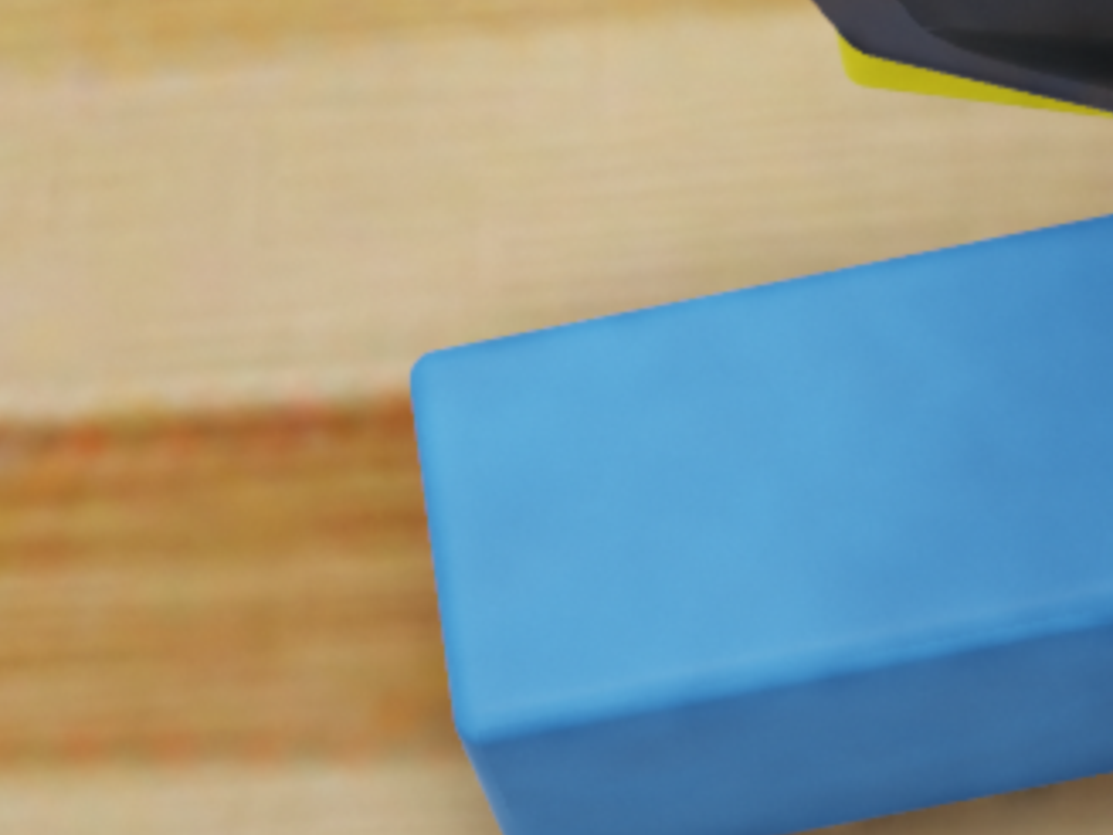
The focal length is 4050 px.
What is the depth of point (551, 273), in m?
0.308
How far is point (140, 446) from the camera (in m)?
0.307
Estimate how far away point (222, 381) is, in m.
0.308
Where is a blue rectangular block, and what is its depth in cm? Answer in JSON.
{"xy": [1073, 425], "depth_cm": 26.4}
